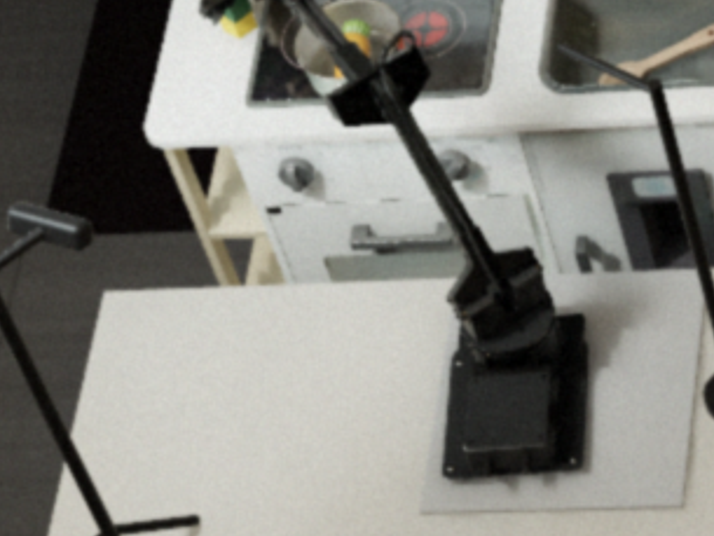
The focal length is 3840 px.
Operator: Now determine: the spot at <150, 235> or the wooden spoon at <691, 43>, which is farther from the camera? Answer in JSON.
Robot: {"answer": "spot at <150, 235>"}
Operator: Now determine: the spot at <26, 64> or the spot at <237, 169>, which is farther from the camera? Answer in JSON.
Robot: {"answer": "spot at <26, 64>"}
Operator: Distance, the spot at <460, 387> to the wooden spoon at <691, 43>? Report lengths in feet. Answer in JSON.
Robot: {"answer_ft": 1.6}
Operator: please estimate depth for the spot at <55, 228>
Report lengths in feet. Answer in JSON.
Robot: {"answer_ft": 11.9}
Operator: Estimate, in the real 3D scene, the distance from the spot at <150, 235> to the spot at <237, 169>. Report lengths in feet. Answer in JSON.
Robot: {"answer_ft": 1.6}
Operator: What is the Euclidean distance between the spot at <55, 228> and the spot at <26, 64>? Report lengths in feet. Answer in JSON.
Robot: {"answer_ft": 5.2}
Operator: Please report the distance between the lens and the spot at <385, 345>. Report lengths in feet. Answer in JSON.
Robot: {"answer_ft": 13.6}
Operator: What is the depth value of the spot at <460, 387>? Report lengths in feet. Answer in JSON.
Robot: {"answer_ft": 13.4}
